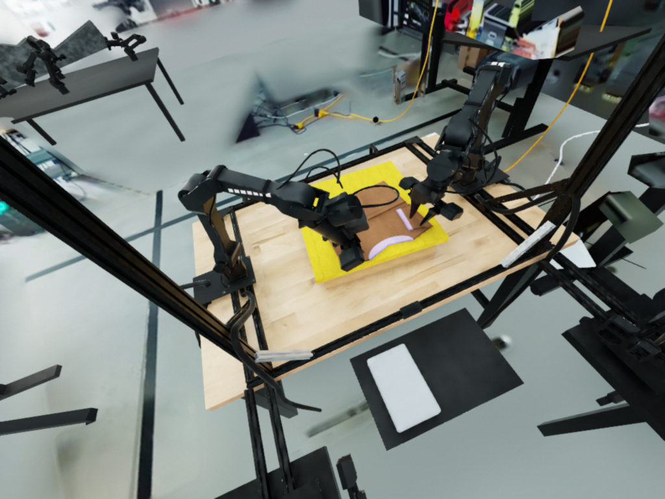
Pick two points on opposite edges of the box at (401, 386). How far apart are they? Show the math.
Real size ~ 11.0 cm
Endpoints: (382, 396), (422, 377)
Size in the image = sqrt((422 - 382)**2 + (396 - 377)**2) = 44 px
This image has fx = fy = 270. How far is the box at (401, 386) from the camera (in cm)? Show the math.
Distance from the camera = focal length * real size / size in the image = 270 * 11.0 / 44 = 67.5 cm
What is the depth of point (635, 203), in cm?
105.0
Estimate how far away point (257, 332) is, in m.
0.809
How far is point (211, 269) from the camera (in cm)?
101.3
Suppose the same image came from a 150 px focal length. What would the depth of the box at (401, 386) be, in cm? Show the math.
Distance from the camera = focal length * real size / size in the image = 150 * 11.0 / 44 = 37.5 cm
